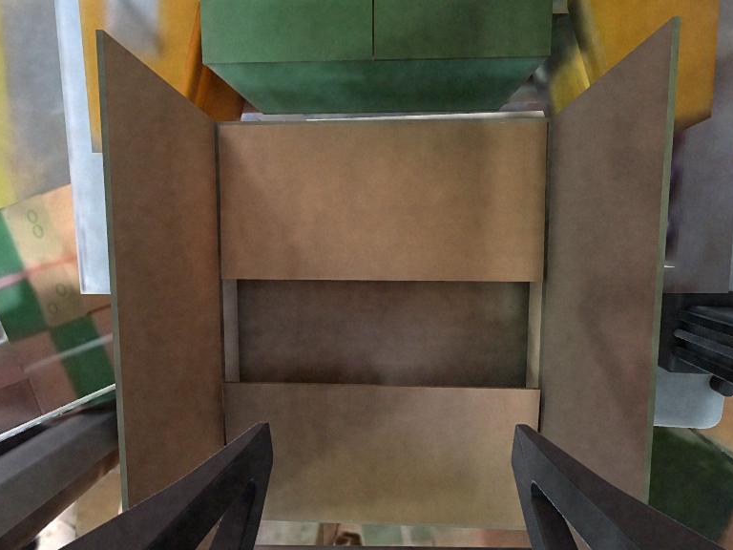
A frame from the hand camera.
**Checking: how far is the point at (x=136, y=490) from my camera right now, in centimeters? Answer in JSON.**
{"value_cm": 14}

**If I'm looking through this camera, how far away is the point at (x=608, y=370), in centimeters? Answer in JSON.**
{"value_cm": 15}

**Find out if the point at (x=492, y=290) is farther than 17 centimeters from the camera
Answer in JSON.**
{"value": true}

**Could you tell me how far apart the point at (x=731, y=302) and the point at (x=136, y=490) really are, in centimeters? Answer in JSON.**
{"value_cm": 91}

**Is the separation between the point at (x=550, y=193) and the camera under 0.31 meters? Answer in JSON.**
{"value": true}

